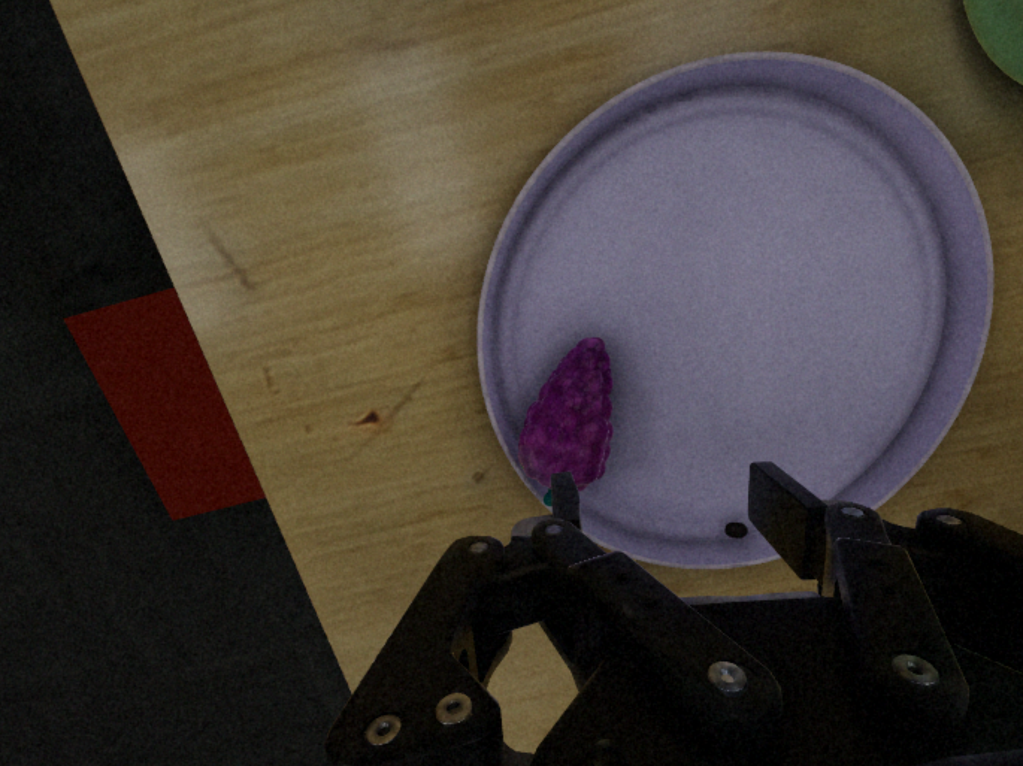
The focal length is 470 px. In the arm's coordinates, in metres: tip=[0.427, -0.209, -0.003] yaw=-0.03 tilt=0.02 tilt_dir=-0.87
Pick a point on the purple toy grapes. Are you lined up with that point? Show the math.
Purple toy grapes: pixel (574, 399)
Where the gripper would land: (615, 412)
Offset right in the picture ≈ -0.025 m
Offset up in the picture ≈ 0.019 m
Picture right, in the arm's axes = (cos(yaw), sin(yaw)) = (cos(-0.03), sin(-0.03)) = (1.000, -0.030)
Picture up, in the arm's axes = (-sin(yaw), cos(yaw)) = (0.030, 1.000)
Move = offset right * picture right + offset up * picture up = -0.025 * (1.000, -0.030) + 0.019 * (0.030, 1.000) = (-0.024, 0.020) m
Target = tip + move = (0.427, -0.209) + (-0.024, 0.020) = (0.403, -0.189) m
Length of the move = sqrt((-0.024)^2 + 0.020^2) = 0.031 m
Lined up (within 0.02 m)? 0.031 >= 0.02, so no
